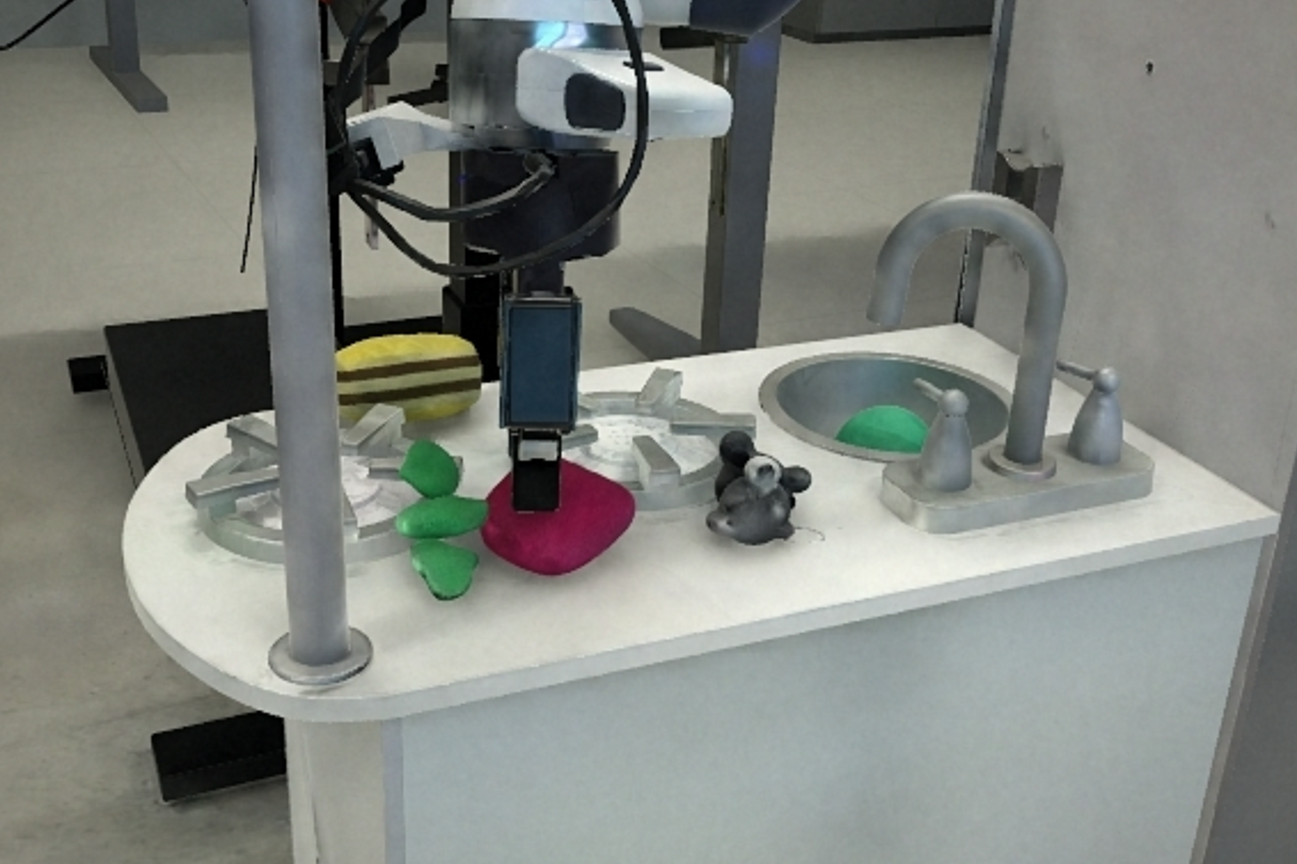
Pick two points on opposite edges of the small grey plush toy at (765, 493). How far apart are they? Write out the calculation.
True size ≈ 4.4 cm
Edge pixels: (756, 545), (772, 458)
Size in pixels = √((772 - 756)² + (545 - 458)²) = 88 px
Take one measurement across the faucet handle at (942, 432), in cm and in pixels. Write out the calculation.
True size ≈ 5.4 cm
Edge pixels: (940, 390), (945, 492)
Size in pixels = √((945 - 940)² + (492 - 390)²) = 102 px
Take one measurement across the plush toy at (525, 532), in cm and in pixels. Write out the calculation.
True size ≈ 10.4 cm
Edge pixels: (399, 515), (613, 544)
Size in pixels = √((613 - 399)² + (544 - 515)²) = 216 px
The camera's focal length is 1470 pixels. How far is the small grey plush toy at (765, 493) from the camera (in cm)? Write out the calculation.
Depth = focal length · true size / size in pixels = 1470 · 4.4 / 88 = 73.5 cm
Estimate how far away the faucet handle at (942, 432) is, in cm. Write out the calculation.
Depth = focal length · true size / size in pixels = 1470 · 5.4 / 102 = 77.8 cm
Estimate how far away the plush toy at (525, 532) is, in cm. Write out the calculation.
Depth = focal length · true size / size in pixels = 1470 · 10.4 / 216 = 70.8 cm
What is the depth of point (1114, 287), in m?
0.901
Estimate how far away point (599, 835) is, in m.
0.700
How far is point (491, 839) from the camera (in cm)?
67.5
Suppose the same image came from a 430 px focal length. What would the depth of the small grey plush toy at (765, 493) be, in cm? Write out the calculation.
Depth = focal length · true size / size in pixels = 430 · 4.4 / 88 = 21.5 cm
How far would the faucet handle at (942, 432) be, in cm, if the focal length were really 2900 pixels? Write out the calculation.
Depth = focal length · true size / size in pixels = 2900 · 5.4 / 102 = 153.5 cm
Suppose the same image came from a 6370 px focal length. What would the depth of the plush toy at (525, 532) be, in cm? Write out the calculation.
Depth = focal length · true size / size in pixels = 6370 · 10.4 / 216 = 306.7 cm
